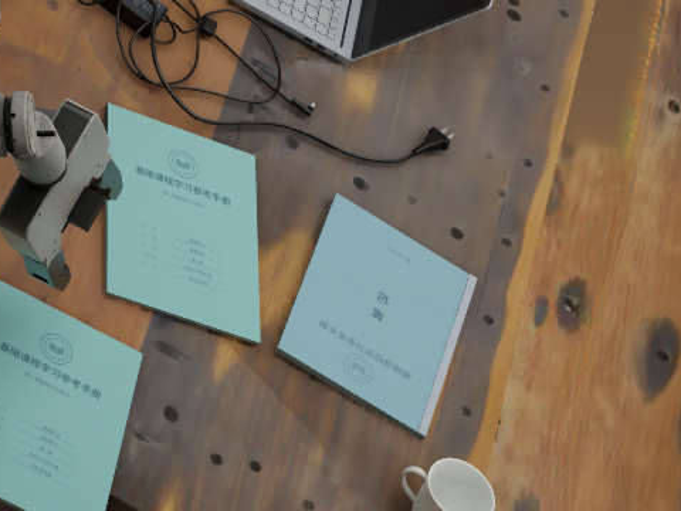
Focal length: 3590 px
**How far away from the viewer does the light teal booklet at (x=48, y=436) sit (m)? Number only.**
4.02

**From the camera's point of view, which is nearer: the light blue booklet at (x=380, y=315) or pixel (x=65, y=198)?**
pixel (x=65, y=198)

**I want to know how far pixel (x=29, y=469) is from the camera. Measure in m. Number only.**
3.98

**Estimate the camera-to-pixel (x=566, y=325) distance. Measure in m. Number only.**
5.10

